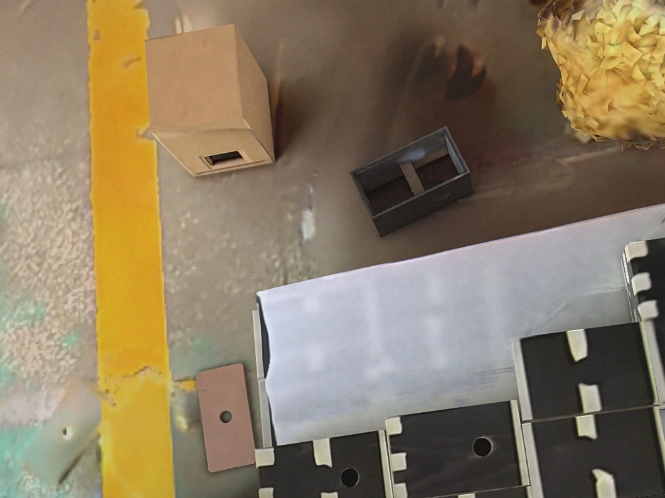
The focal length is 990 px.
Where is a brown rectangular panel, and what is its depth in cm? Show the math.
Location: (219, 397)
Opposite edges: (218, 367), (233, 467)
Size in the image = √((233 - 218)² + (467 - 367)²) = 101 px
Real size ≈ 20.5 cm
Depth = focal length · real size / size in the image = 990 · 20.5 / 101 = 200.9 cm
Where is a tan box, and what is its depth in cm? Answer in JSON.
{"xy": [198, 69], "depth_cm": 192.6}
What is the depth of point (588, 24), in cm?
191.7
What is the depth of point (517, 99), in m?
2.108
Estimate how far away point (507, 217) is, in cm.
204.2
